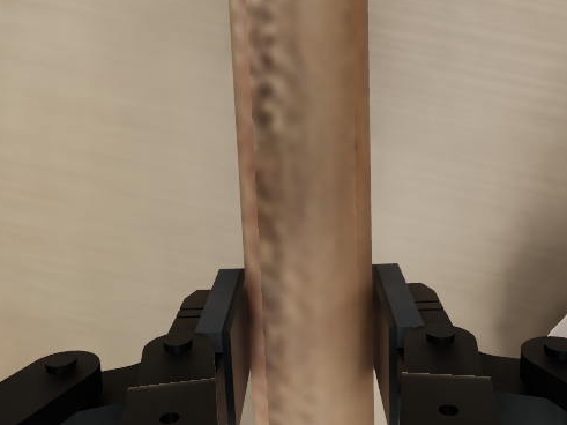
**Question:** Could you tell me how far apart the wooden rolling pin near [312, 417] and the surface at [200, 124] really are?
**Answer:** 16.4 cm

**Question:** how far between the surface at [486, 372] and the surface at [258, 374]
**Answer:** 5.4 cm

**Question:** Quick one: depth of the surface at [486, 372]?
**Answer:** 11.3 cm

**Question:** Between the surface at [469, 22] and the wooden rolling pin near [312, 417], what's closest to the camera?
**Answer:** the wooden rolling pin near [312, 417]

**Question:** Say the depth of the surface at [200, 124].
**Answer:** 28.0 cm

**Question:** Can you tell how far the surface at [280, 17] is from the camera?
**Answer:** 12.2 cm

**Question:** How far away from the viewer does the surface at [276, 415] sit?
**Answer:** 14.6 cm

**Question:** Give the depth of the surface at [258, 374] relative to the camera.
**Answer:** 14.8 cm

